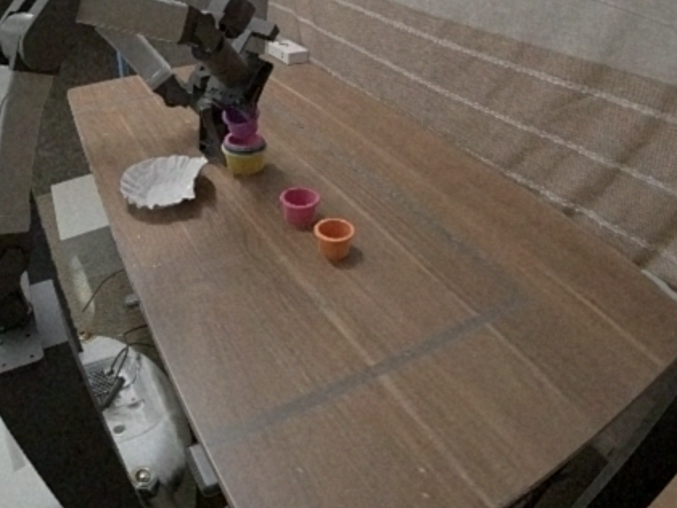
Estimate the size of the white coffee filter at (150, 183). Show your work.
Actual size ≈ 13.7 cm
Opposite edges: (120, 188), (194, 178)
Size in pixels = √((194 - 120)² + (188 - 178)²) = 75 px
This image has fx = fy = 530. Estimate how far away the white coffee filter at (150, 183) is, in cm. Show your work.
Depth = focal length · actual size / size in pixels = 530 · 13.7 / 75 = 96.8 cm
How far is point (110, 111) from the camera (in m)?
1.268
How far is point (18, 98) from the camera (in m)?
0.528
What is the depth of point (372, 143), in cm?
111.4
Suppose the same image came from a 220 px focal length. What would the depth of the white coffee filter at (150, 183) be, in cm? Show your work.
Depth = focal length · actual size / size in pixels = 220 · 13.7 / 75 = 40.2 cm
